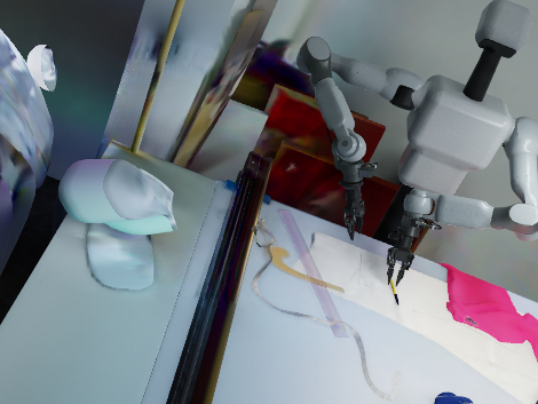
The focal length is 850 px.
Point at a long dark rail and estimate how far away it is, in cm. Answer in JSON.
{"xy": [194, 378], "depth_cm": 227.8}
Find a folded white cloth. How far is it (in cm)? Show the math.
Location: (109, 195)
Edges: (100, 159), (153, 277)
Apparent size = sqrt((153 - 100)**2 + (277 - 159)**2) = 129 px
True size ~ 39.4 cm
Distance from the camera = focal length * true size / apparent size = 850 * 39.4 / 129 = 259.6 cm
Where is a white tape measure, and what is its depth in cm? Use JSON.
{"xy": [260, 271], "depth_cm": 274.6}
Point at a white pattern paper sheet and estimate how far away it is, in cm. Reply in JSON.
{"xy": [414, 290], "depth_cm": 297.3}
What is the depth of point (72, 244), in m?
2.552
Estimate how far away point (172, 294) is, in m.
2.524
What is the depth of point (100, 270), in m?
2.485
